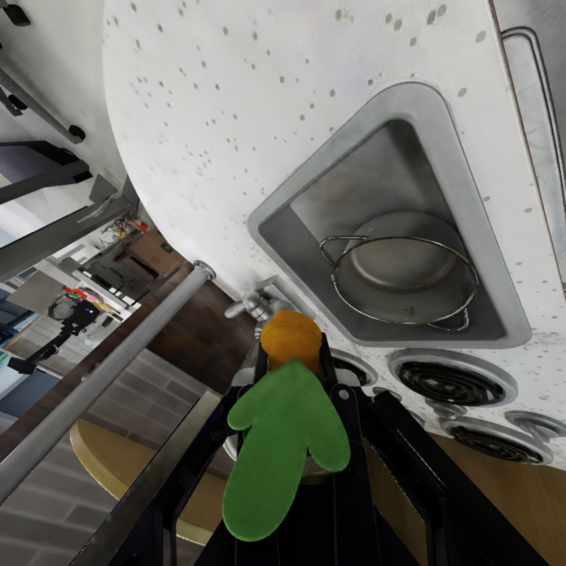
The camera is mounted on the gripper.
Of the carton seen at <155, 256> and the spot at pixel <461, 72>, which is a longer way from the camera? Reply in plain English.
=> The carton seen at <155, 256> is further.
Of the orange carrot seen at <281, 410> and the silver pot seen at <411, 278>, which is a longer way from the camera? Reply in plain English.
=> The silver pot is further.
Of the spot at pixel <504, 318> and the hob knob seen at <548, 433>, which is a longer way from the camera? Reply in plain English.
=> The hob knob seen at <548, 433> is further.
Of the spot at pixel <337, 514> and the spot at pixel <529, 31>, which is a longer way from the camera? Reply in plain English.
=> The spot at pixel <529, 31> is further.
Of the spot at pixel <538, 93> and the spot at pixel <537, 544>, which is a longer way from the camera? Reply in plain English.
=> The spot at pixel <537, 544> is further.
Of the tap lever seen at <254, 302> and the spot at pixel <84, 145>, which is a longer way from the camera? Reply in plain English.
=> The spot at pixel <84, 145> is further.
